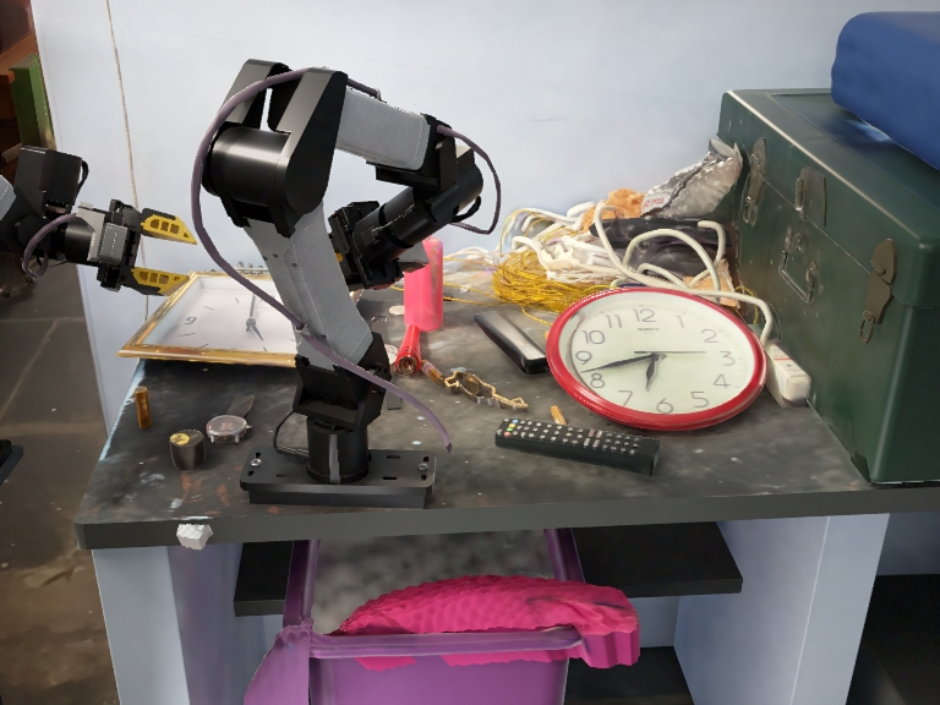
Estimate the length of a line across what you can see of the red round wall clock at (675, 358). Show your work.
Actual size ≈ 26.7 cm
Edges: (547, 358), (765, 358)
Size in pixels = 765 - 547 = 218 px
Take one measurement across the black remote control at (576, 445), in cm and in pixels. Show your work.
Actual size ≈ 18.2 cm
Edges: (495, 433), (658, 458)
Size in pixels = √((658 - 495)² + (458 - 433)²) = 165 px
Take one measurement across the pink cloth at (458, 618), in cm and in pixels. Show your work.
Actual size ≈ 31.7 cm
Edges: (349, 617), (638, 622)
Size in pixels = √((638 - 349)² + (622 - 617)²) = 289 px
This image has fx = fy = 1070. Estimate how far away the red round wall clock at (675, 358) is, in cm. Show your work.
Distance from the camera = focal length × actual size / size in pixels = 1070 × 26.7 / 218 = 131.1 cm
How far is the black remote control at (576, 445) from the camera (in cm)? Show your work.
Distance from the camera = focal length × actual size / size in pixels = 1070 × 18.2 / 165 = 118.0 cm
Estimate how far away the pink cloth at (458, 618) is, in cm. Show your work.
Distance from the camera = focal length × actual size / size in pixels = 1070 × 31.7 / 289 = 117.4 cm
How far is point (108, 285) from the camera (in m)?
1.266
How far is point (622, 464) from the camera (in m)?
1.164
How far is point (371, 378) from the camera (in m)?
1.030
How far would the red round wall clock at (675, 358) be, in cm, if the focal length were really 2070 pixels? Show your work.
Distance from the camera = focal length × actual size / size in pixels = 2070 × 26.7 / 218 = 253.5 cm
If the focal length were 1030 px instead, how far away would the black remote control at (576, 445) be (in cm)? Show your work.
Distance from the camera = focal length × actual size / size in pixels = 1030 × 18.2 / 165 = 113.6 cm
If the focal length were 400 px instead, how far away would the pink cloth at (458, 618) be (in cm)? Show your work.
Distance from the camera = focal length × actual size / size in pixels = 400 × 31.7 / 289 = 43.9 cm
